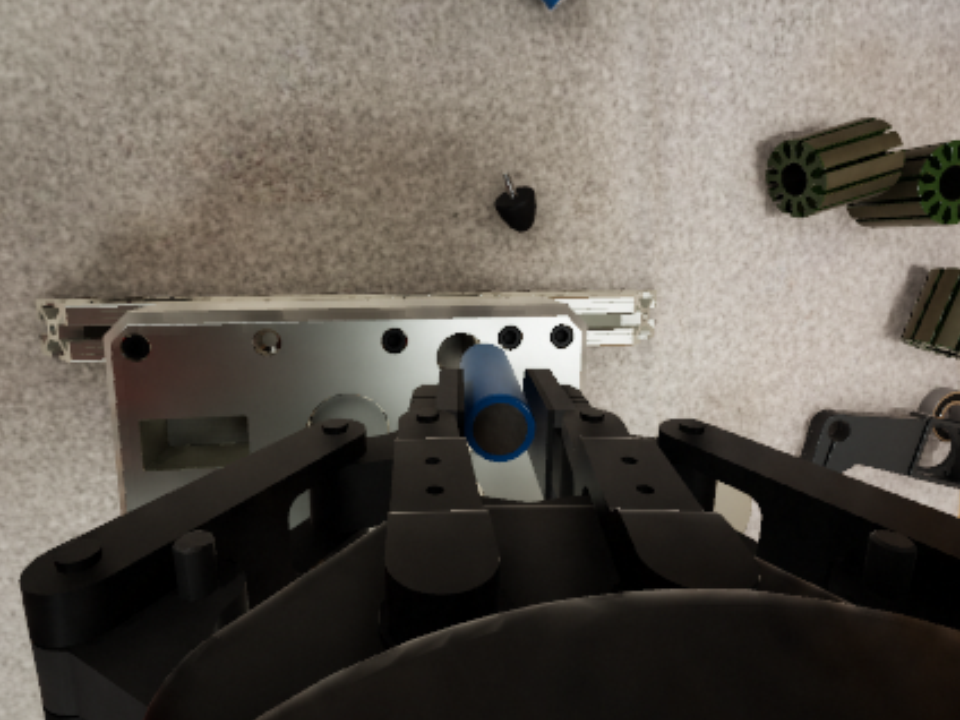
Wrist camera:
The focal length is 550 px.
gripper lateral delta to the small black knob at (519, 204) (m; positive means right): 0.02
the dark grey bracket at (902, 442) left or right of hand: right
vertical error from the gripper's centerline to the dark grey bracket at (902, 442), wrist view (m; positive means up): -0.07
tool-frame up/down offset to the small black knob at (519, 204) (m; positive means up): 0.06
